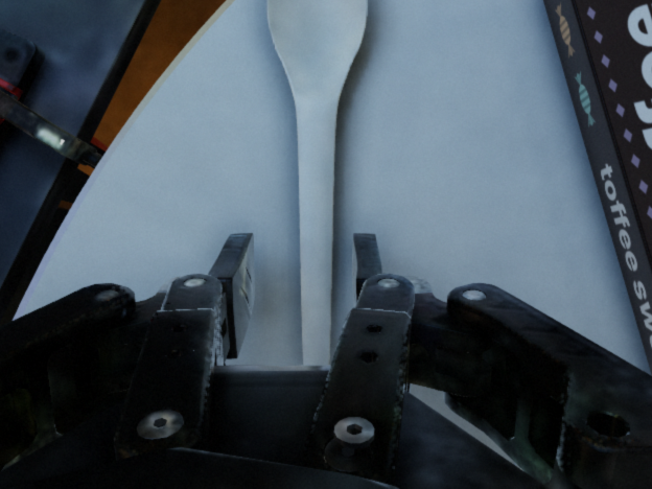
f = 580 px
Please tell me if, in the camera image, the end effector must shift up or down to be aimed at the point at column 83, row 78. up
Would moving the gripper 30 millimetres in its pointing direction leave it still before the point at column 237, row 23? Reply YES or NO. YES
how much further does the gripper need to advance to be level with the point at column 83, row 78
[mm] Write numbers in words. two hundred eighteen millimetres
Which way should you move, and how far in each direction, so you point directly at the point at column 237, row 23, in mm? Write numbers in words. left: twenty-five millimetres; up: seventy-two millimetres
For the next grasp on the point at column 83, row 78, shift left or shift right? left
